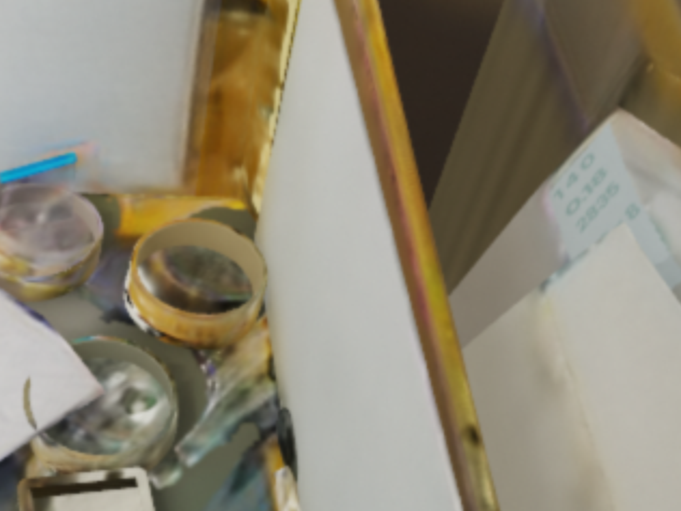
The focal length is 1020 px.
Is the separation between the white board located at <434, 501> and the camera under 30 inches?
yes
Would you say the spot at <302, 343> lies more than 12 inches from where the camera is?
yes
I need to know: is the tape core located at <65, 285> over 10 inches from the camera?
yes
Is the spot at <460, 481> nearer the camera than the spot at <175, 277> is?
yes
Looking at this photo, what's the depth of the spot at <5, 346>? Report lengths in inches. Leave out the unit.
21.0
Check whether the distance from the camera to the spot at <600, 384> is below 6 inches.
no
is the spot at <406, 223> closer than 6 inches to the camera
no
